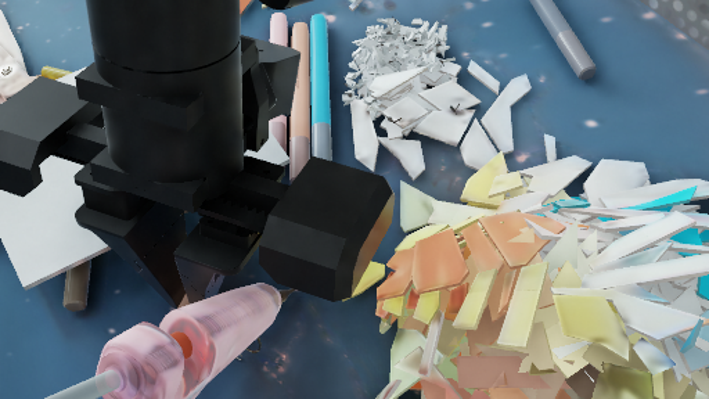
Order the point at (554,189) and the pink glue gun @ (162,352) by distance to the camera: which is closest?
the pink glue gun @ (162,352)
Depth check: which is nearer the camera, the point at (345,115) or the point at (543,319)?
the point at (543,319)
Estimate the distance that separates the point at (345,115) and the white scrap @ (540,178).
12.7 cm
I want to know how far the pink glue gun @ (162,352) is from the point at (543,319).
16.0 cm
